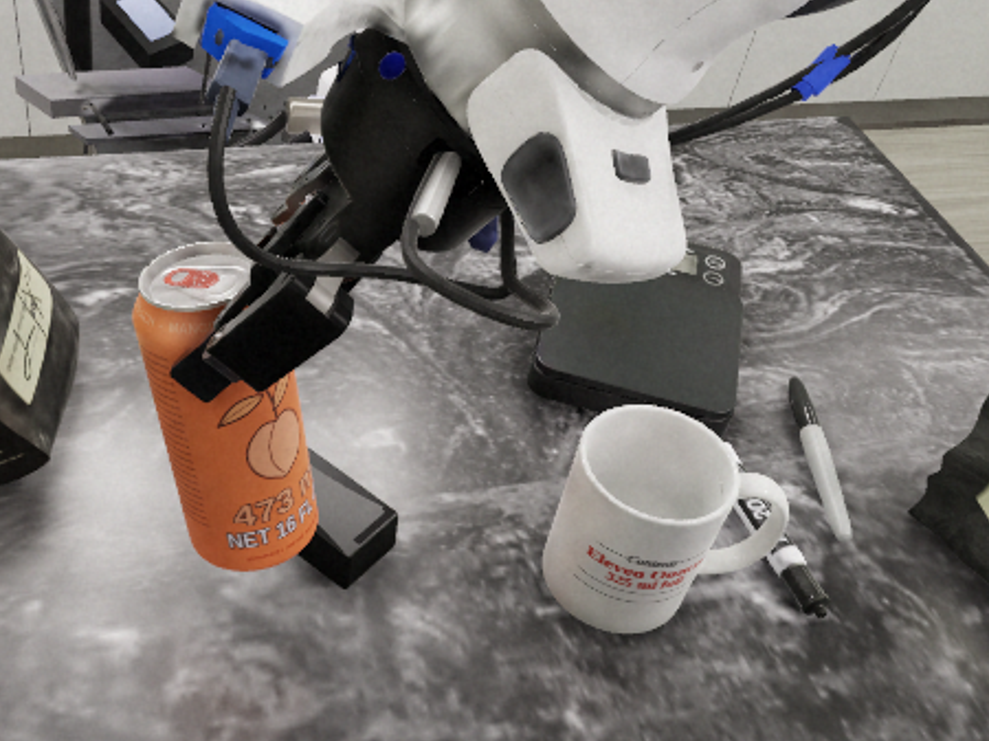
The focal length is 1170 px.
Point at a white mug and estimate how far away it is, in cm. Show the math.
Location: (671, 465)
Edges: (576, 617), (719, 437)
Apparent size = √((719 − 576)² + (617 − 437)²) = 230 px
Real size ≈ 12.1 cm
Distance = focal length × real size / apparent size = 1170 × 12.1 / 230 = 61.6 cm
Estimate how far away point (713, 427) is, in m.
0.724
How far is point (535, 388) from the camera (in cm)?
74.4
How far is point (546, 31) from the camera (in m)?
0.351
